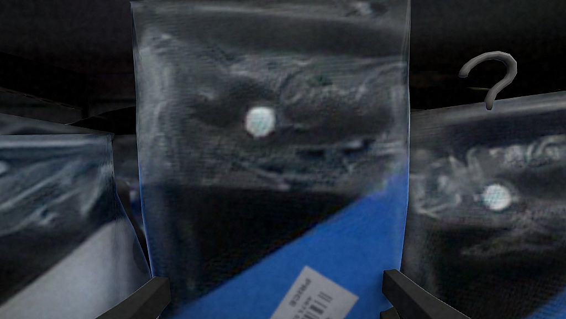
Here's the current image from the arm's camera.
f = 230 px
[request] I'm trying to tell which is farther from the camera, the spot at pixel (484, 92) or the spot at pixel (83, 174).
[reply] spot at pixel (484, 92)
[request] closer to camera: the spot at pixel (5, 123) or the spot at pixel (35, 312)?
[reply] spot at pixel (35, 312)
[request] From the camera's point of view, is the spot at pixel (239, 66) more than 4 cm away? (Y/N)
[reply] Y
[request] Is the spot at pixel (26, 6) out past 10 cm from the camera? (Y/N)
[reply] Y
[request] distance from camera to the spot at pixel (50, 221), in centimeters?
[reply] 8
